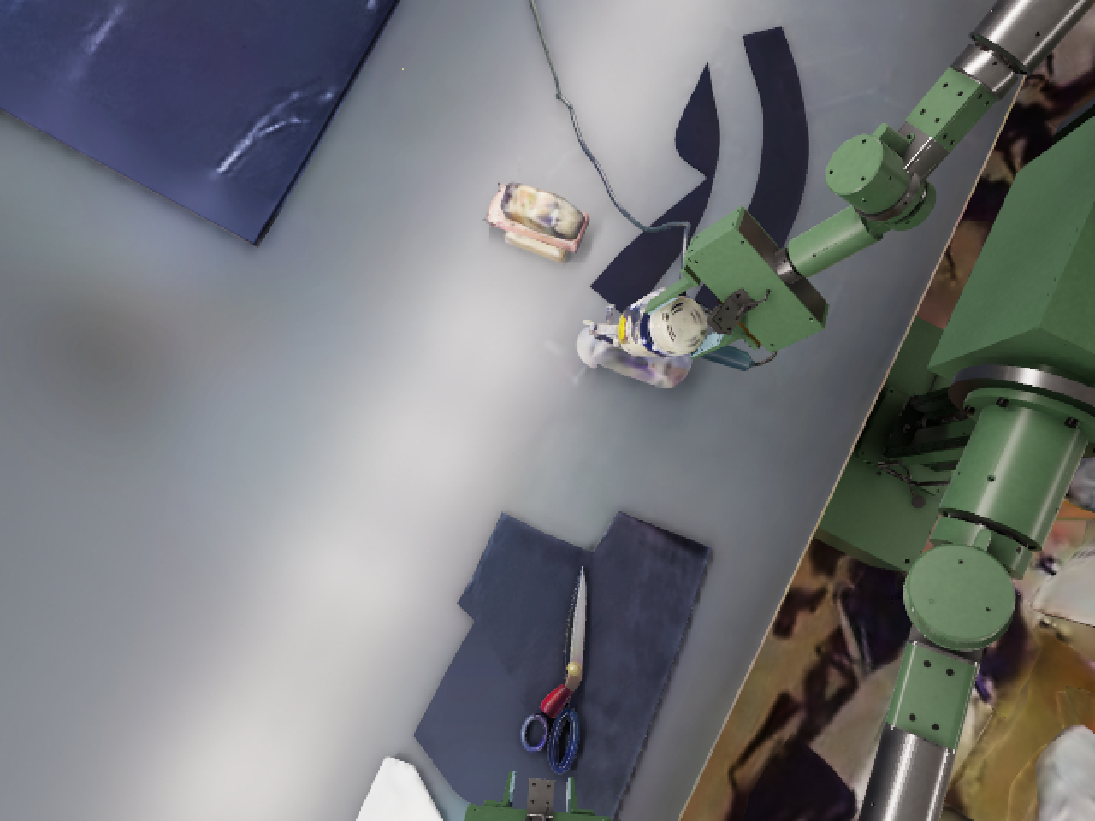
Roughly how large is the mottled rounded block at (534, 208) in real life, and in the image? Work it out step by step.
Real span ≈ 12.0 cm
Edge pixels: (503, 198), (583, 225)
Span in the image = √((583 - 503)² + (225 - 198)²) = 84 px
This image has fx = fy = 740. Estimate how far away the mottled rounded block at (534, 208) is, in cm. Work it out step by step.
Distance from the camera = focal length × real span / span in the image = 740 × 12.0 / 84 = 105.7 cm
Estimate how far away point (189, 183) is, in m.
1.14
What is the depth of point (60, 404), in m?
1.12
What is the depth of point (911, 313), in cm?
112.1
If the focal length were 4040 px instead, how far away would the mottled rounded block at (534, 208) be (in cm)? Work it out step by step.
Distance from the camera = focal length × real span / span in the image = 4040 × 12.0 / 84 = 577.1 cm
